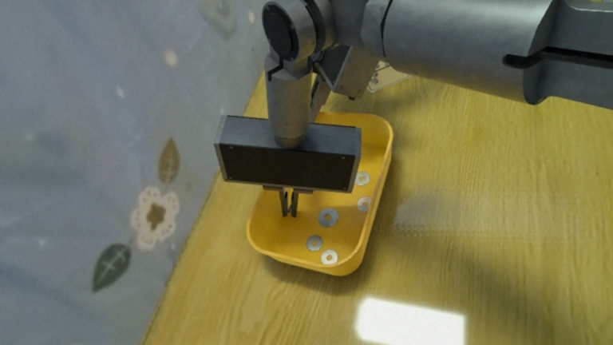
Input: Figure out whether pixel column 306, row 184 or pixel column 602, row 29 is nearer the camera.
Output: Pixel column 602, row 29 sits closer.
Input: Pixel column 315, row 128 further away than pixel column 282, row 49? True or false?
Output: True.
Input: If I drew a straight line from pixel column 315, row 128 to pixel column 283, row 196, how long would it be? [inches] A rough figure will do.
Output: About 5 inches.
